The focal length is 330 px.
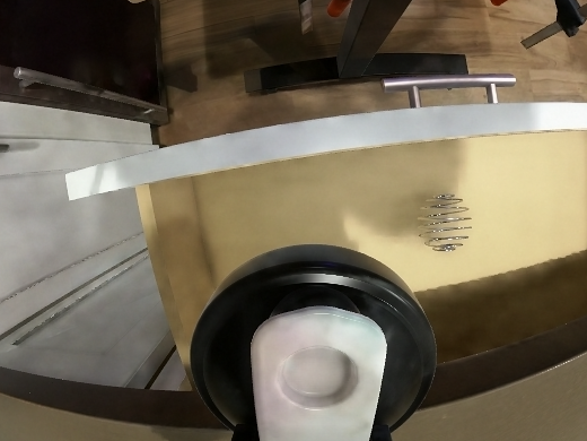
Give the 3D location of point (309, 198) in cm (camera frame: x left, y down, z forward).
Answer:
(-1.5, -2.1, 30.9)

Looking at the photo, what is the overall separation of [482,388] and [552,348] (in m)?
0.067

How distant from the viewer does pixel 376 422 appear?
9.7 centimetres

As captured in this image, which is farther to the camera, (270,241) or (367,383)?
(270,241)

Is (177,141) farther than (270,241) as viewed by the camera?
Yes

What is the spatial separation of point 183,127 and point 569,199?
1080 millimetres

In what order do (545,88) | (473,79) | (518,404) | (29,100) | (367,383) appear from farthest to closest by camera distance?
1. (545,88)
2. (29,100)
3. (473,79)
4. (518,404)
5. (367,383)

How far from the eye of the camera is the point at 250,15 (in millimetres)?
967

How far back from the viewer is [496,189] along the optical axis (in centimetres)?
29.6

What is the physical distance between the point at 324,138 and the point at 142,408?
21.7 cm

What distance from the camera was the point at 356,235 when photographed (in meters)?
0.313

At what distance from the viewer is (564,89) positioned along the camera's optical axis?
3.038 feet

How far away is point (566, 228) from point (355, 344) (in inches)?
15.06

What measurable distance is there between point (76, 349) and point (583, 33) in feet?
6.177

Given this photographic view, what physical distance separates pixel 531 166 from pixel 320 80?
2.319 feet

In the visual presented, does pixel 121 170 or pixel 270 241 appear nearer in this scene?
pixel 121 170

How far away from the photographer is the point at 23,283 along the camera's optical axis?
1.261ft

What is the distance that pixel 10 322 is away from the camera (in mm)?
337

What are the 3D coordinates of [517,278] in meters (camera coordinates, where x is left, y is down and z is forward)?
(-0.257, 0.069, 0.312)

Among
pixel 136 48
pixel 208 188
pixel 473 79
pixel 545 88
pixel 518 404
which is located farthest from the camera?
pixel 545 88

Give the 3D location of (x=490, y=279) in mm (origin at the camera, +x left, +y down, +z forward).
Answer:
(-217, 67, 314)

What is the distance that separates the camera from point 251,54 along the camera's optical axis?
99.4 centimetres

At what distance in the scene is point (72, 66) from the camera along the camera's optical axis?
53.2 cm
